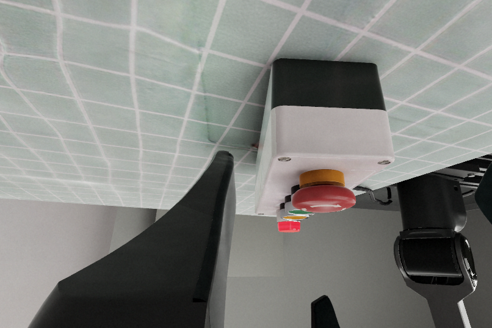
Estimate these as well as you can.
1. Tool tip moves 40 mm along its heading. Still short of the surface at (x=363, y=116) afterwards?
yep
2. Calculate the end-effector-frame translation, excluding approach, that aligns the gripper with the surface at (x=363, y=116).
right: 19 mm, up: 1 mm
3. Forward distance along the tool axis, fingertips to the surface at (x=313, y=116)?
about 50 mm
4. Can you confirm the surface at (x=132, y=140) lies to the right of the end effector?
nope
5. Still short of the surface at (x=132, y=140) after the jaws advance 220 mm straight ahead?
nope
6. gripper axis vs the surface at (x=313, y=116): inside 20 mm?
yep
